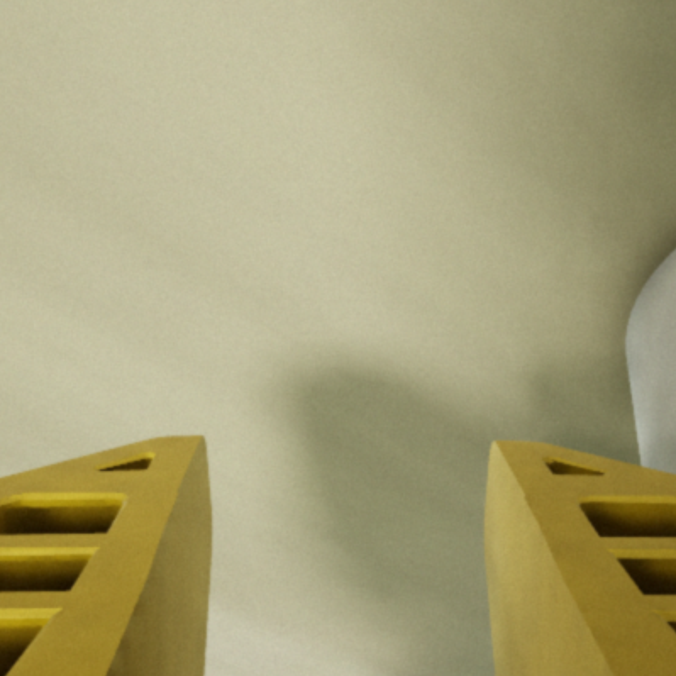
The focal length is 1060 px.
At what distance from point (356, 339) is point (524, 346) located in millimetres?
32

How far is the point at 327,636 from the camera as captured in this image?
31.3cm

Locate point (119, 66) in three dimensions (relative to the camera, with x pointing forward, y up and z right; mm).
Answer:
(161, 42, -34)

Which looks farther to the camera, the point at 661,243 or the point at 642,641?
the point at 661,243

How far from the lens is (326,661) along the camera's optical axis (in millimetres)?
326

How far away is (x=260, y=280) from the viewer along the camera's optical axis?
0.196 metres

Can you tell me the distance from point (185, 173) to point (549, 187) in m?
0.060

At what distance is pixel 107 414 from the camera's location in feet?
0.767

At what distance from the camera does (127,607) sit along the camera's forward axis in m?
0.067

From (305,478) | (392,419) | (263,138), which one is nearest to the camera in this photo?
(263,138)

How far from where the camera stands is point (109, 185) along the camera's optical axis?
18.1 cm

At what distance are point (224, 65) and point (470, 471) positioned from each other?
0.118 m

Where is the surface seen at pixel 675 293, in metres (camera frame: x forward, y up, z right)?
(0.176, 0.007, 0.056)

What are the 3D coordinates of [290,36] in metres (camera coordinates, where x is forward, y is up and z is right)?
(0.154, 0.044, -0.007)

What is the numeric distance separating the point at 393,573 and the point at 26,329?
0.393 ft

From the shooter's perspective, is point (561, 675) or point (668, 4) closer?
point (561, 675)

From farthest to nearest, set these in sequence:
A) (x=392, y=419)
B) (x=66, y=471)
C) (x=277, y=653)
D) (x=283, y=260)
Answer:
(x=277, y=653), (x=392, y=419), (x=283, y=260), (x=66, y=471)

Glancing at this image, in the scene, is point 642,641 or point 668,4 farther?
point 668,4

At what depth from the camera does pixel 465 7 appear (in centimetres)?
14.8

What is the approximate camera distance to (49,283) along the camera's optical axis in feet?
0.661

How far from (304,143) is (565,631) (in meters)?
0.113

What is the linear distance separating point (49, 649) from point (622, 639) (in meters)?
0.033

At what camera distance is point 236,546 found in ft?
0.904
